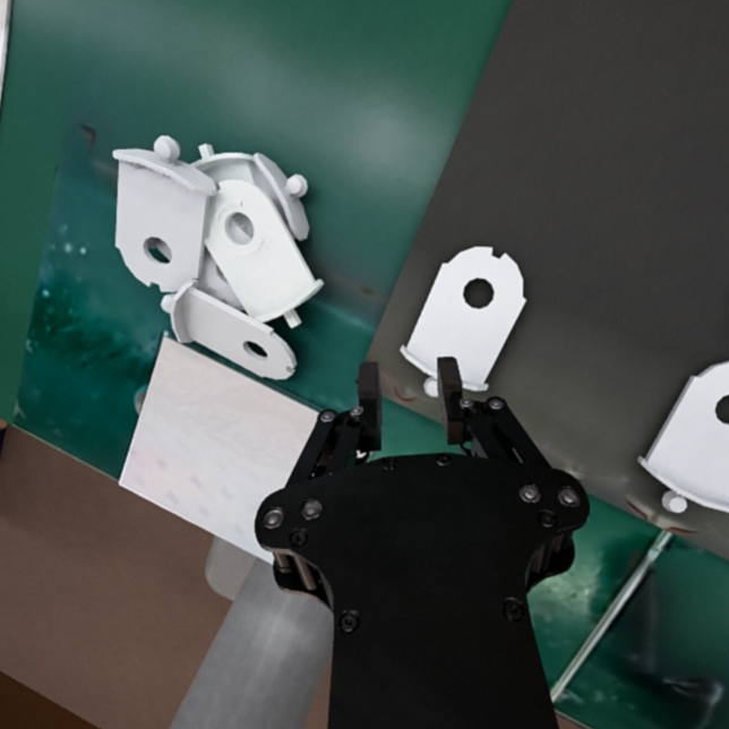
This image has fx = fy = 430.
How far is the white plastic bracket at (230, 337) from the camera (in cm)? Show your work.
Real size ≈ 9.7 cm
Edge pixels: (164, 295), (289, 375)
Size in the image = √((289 − 164)² + (375 − 295)²) = 148 px
Distance from the camera = focal length × real size / size in the image = 430 × 9.7 / 148 = 28.2 cm
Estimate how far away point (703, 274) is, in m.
0.250
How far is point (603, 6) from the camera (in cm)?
23.4
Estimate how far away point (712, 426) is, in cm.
25.6
